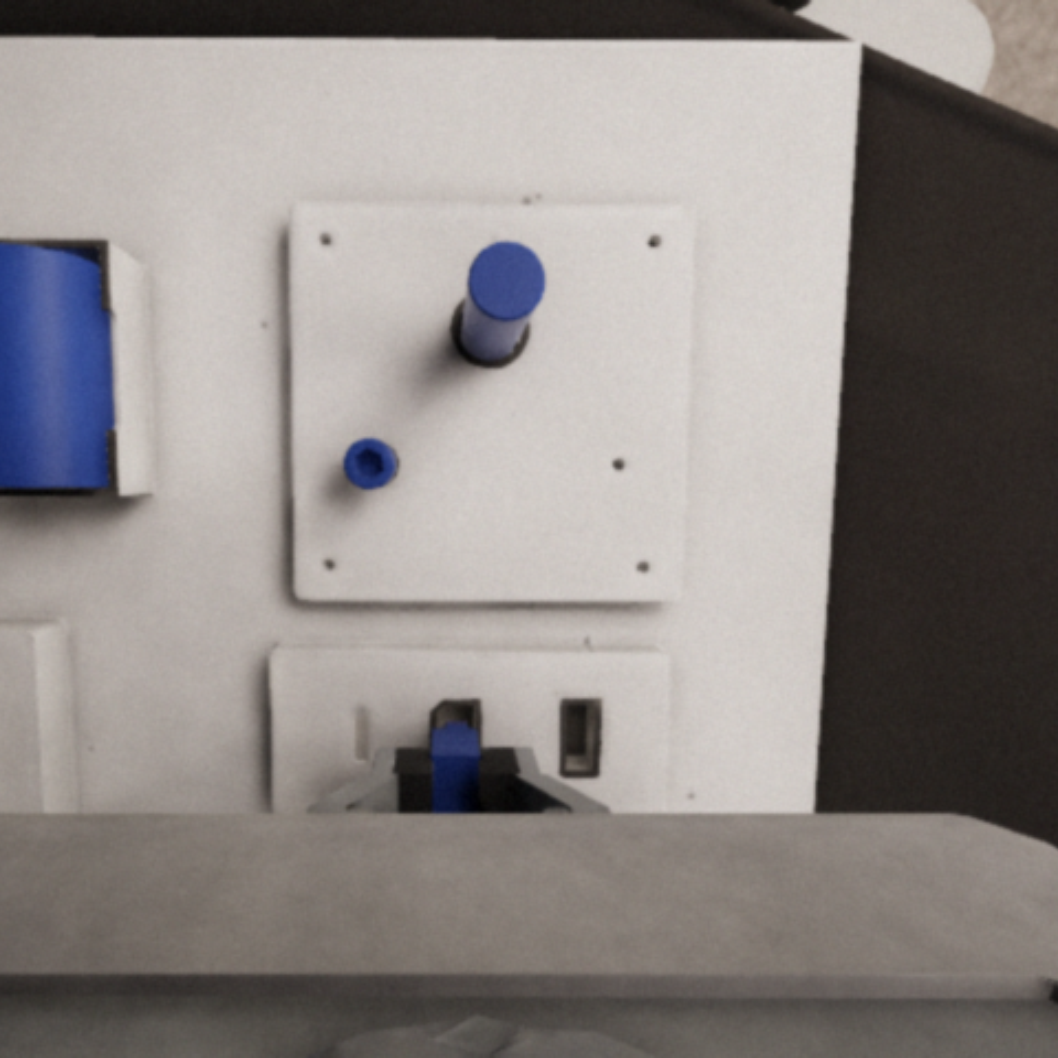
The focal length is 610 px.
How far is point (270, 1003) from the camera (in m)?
0.074
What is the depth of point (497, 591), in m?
0.177
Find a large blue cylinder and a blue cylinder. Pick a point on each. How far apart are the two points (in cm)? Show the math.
Large blue cylinder: pixel (62, 327), depth ≈ 15.1 cm
Blue cylinder: pixel (510, 270), depth ≈ 12.8 cm
Offset across the image ≈ 10.7 cm
Depth offset = 15.1 - 12.8 = 2.3 cm
Total distance = √(offset across the image² + depth offset²) = √(10.7² + 2.3²) = 10.9 cm
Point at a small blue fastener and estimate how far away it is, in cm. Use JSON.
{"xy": [366, 459], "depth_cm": 15.8}
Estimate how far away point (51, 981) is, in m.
0.075
